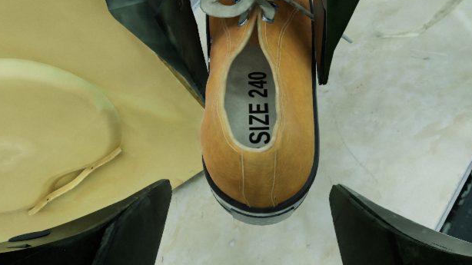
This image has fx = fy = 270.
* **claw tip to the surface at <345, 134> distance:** 213 mm
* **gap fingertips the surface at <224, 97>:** 44 mm
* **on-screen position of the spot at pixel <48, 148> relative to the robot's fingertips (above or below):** above
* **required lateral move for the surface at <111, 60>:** left
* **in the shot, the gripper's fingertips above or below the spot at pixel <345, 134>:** below
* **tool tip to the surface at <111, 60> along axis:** 143 mm
